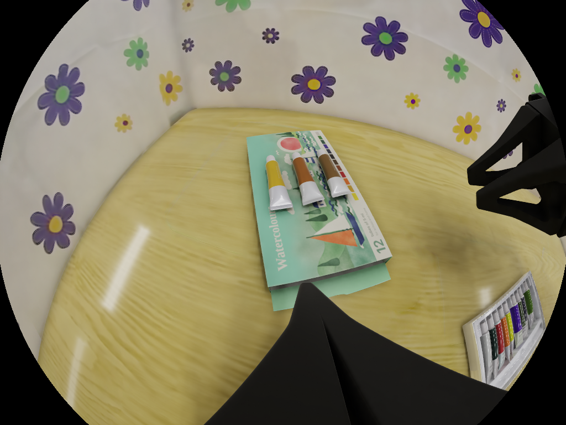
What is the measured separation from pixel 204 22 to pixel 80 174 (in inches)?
11.56

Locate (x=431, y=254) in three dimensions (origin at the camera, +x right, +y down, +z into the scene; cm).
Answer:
(14.4, 4.1, 15.2)

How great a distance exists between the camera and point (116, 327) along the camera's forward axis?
107 mm

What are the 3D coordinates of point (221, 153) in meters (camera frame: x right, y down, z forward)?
(-0.079, -0.077, 0.240)

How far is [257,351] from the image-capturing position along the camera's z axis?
4.38 inches

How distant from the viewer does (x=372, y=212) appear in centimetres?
18.3

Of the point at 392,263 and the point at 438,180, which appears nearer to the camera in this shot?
the point at 392,263

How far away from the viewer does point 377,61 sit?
0.711ft

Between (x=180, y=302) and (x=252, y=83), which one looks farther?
(x=252, y=83)

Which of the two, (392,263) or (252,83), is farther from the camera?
(252,83)

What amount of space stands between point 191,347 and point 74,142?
0.831 feet

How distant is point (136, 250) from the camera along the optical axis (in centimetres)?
15.4

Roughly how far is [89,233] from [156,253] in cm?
12.7

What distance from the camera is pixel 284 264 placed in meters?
0.13

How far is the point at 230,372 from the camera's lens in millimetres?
101

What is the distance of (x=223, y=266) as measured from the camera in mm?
150

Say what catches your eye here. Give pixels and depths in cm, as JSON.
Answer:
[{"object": "reddish brown paint tube", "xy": [303, 175], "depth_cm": 17.2}, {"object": "yellow ochre paint tube", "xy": [275, 203], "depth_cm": 15.9}, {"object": "white paint tube tray", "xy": [470, 331], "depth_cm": 9.3}]

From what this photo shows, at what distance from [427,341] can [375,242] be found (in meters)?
0.10
